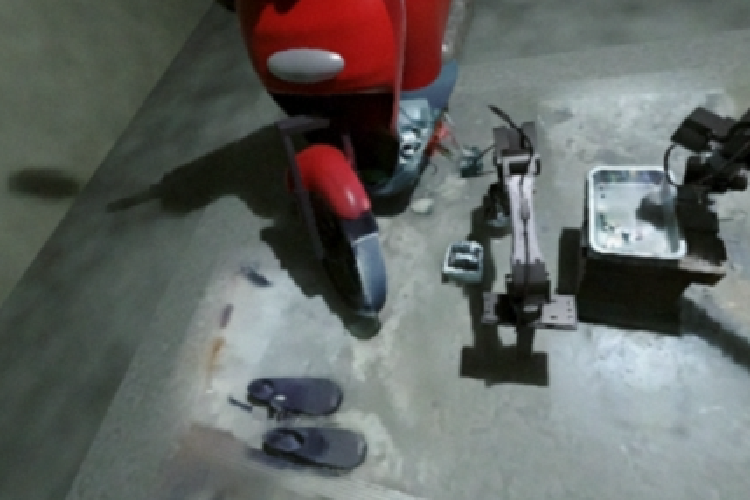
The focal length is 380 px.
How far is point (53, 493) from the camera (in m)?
1.29
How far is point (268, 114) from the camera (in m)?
2.13
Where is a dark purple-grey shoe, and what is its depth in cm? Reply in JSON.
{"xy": [298, 444], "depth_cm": 115.7}
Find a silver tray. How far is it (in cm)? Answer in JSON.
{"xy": [638, 217], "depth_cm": 94.8}
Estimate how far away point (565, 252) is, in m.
1.28
